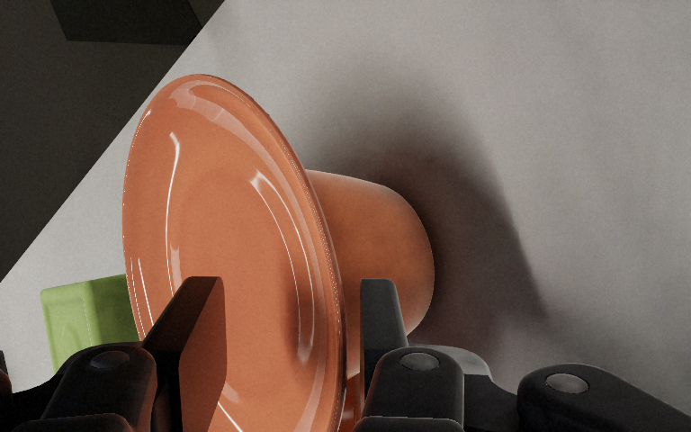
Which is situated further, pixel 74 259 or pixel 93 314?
pixel 74 259

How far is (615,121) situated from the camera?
5.42 inches

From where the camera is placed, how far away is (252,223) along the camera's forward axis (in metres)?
0.161

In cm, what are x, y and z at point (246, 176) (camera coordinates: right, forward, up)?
(-2.2, 16.0, 0.9)

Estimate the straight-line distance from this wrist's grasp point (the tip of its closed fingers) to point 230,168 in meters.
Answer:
0.041

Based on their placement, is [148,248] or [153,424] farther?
[148,248]

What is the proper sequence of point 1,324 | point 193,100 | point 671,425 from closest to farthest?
point 671,425 → point 193,100 → point 1,324

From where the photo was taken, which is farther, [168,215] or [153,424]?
[168,215]

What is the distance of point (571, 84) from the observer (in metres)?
0.144

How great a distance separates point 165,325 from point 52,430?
0.044 metres

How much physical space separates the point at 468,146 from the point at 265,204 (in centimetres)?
4.8

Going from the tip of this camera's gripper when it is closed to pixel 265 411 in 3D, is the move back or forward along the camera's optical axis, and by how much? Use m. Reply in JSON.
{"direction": "forward", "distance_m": 0.024}

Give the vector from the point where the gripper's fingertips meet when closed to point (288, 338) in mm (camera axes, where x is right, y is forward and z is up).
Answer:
(-1, 12, -5)

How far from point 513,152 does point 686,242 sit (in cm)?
4.1

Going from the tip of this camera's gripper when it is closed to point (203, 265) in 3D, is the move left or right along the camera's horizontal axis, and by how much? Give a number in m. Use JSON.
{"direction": "left", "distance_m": 0.025}

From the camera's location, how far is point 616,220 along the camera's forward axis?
140 mm

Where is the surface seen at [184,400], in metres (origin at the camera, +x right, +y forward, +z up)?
(-0.024, 0.110, -0.028)

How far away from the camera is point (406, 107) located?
181 millimetres

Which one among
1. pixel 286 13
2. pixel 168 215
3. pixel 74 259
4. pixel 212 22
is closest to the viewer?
pixel 168 215

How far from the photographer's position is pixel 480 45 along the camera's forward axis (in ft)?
0.526

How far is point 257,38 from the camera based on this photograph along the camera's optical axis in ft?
0.751

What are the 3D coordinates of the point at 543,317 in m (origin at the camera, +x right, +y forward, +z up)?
(0.043, 0.157, -0.022)

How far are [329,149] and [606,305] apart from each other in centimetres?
9.2

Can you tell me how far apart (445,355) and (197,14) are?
1.592 metres

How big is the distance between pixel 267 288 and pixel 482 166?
0.181 feet

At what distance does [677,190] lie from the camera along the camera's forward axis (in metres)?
0.130

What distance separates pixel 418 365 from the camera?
3.79 inches
